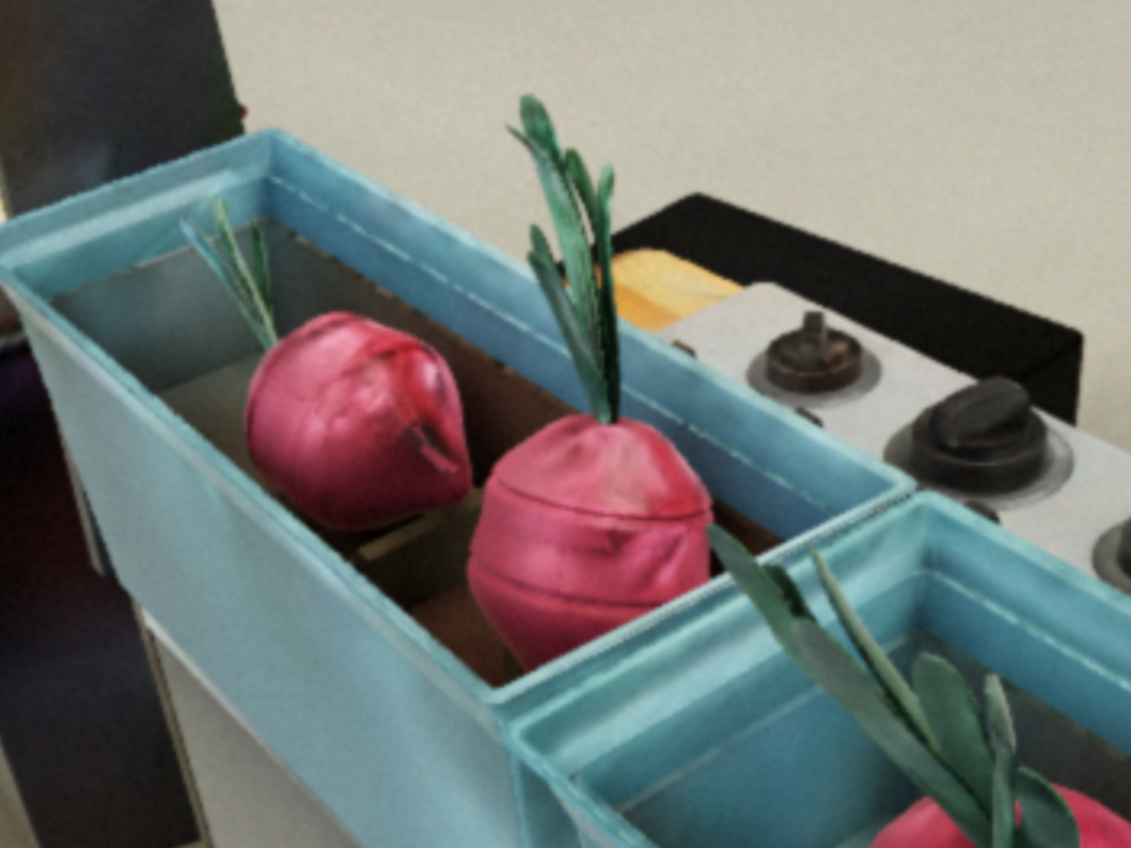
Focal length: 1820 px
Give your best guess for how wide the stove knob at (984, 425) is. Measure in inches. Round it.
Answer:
2 inches.
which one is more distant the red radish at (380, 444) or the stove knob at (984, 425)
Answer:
The stove knob.
